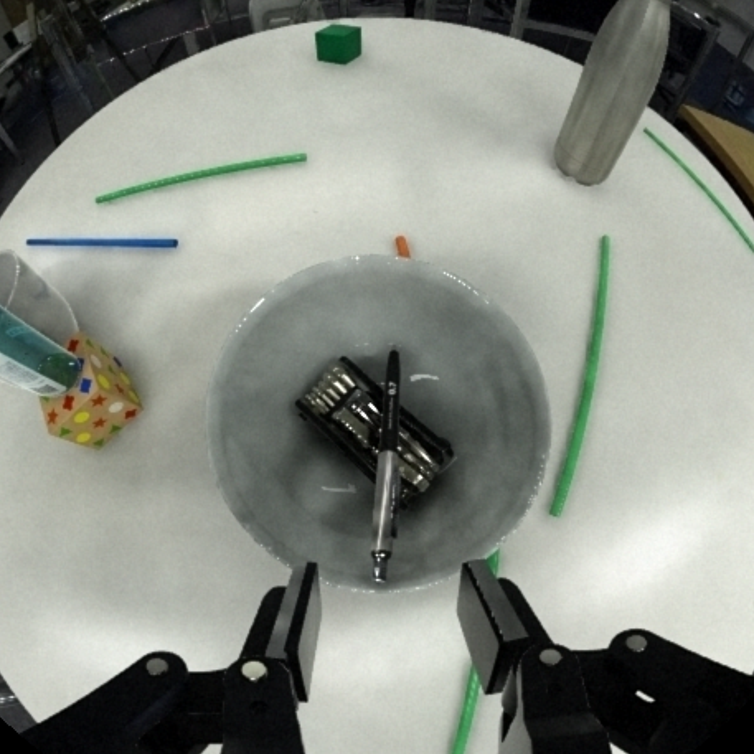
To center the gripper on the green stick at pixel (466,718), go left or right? Right, judging by the image.
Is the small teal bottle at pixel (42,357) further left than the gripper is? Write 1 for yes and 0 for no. 1
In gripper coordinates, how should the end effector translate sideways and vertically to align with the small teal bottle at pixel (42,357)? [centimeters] Go 18.9cm to the left and 6.4cm up.
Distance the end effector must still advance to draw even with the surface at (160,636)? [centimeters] 7.4cm.
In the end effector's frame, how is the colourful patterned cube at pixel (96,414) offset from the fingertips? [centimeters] It's 18.5cm to the left, 2.6cm up and 9.9cm forward in the gripper's frame.
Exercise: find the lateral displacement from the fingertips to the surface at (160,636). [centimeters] It's 14.8cm to the left.
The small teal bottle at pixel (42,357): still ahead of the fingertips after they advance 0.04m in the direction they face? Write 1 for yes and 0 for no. 1
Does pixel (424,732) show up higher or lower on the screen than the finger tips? In the picture, pixel (424,732) appears lower than the finger tips.
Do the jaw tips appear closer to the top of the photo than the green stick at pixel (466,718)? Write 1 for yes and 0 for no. 1.
